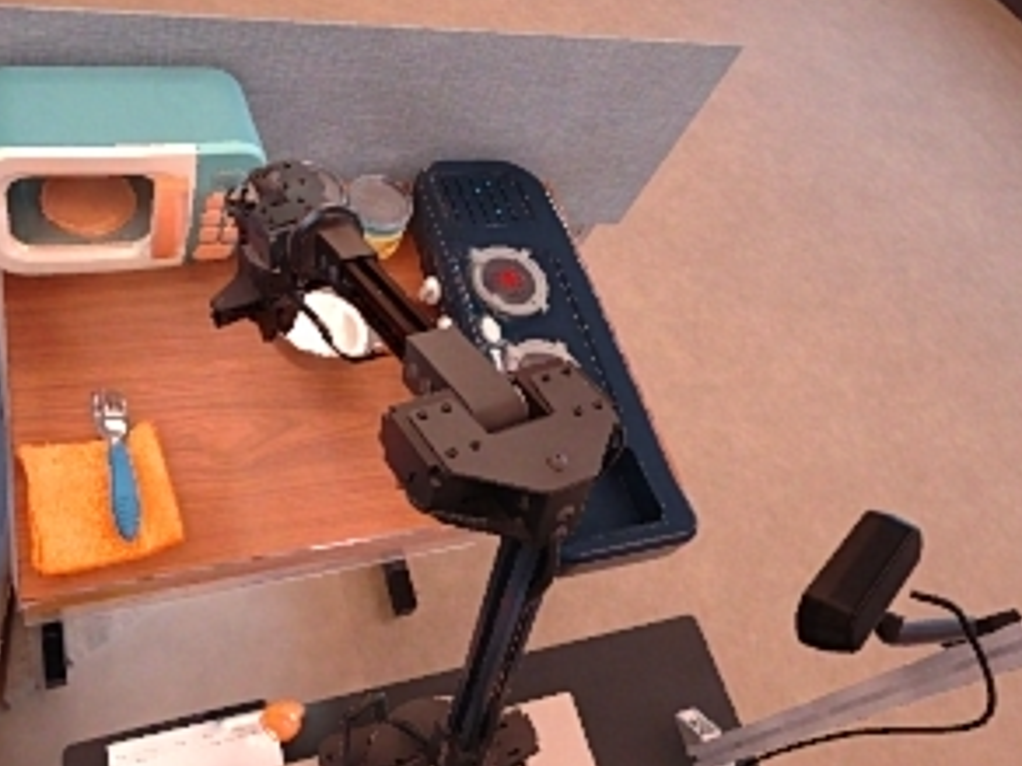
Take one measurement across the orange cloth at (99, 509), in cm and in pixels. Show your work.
Real size ~ 10.4 cm
Opposite edges: (86, 441), (111, 566)
Apparent size = sqrt((111 - 86)**2 + (566 - 441)**2) = 127 px
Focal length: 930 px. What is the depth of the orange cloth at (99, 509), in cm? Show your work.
Distance from the camera = focal length * real size / apparent size = 930 * 10.4 / 127 = 76.2 cm
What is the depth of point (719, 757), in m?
0.72
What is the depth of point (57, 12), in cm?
73.3
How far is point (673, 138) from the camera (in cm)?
109.7
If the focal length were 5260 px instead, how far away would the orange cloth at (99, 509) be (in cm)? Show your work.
Distance from the camera = focal length * real size / apparent size = 5260 * 10.4 / 127 = 430.7 cm
